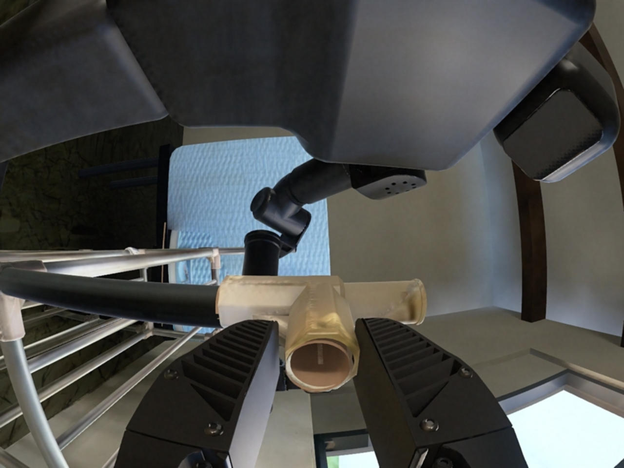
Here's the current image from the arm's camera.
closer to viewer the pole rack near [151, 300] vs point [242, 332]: point [242, 332]
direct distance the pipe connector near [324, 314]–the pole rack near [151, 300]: 8.5 cm
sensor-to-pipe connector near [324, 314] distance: 10.2 cm
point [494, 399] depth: 5.0 cm
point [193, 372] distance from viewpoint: 6.7 cm
